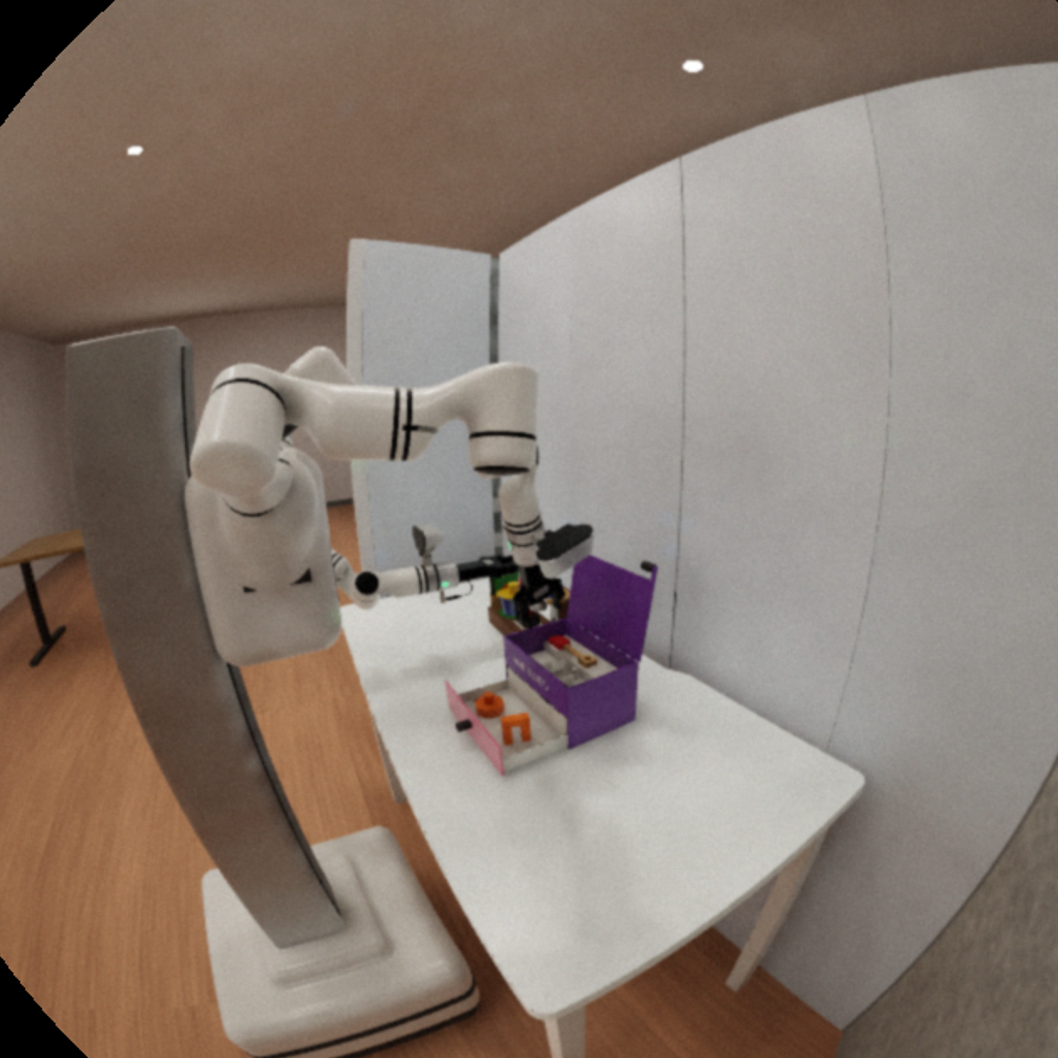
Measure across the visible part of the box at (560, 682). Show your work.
True span ~ 36.5 cm
Opposite edges: (483, 753), (652, 598)
Span in pixels = sqrt((652 - 483)**2 + (753 - 598)**2) = 229 px
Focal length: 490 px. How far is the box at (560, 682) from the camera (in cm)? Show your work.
Distance = focal length * true span / span in pixels = 490 * 36.5 / 229 = 78.1 cm
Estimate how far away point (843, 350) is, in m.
0.60
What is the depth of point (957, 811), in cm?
50.4
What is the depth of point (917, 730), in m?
0.57
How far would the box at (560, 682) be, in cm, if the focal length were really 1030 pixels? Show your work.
Distance = focal length * true span / span in pixels = 1030 * 36.5 / 229 = 164.2 cm
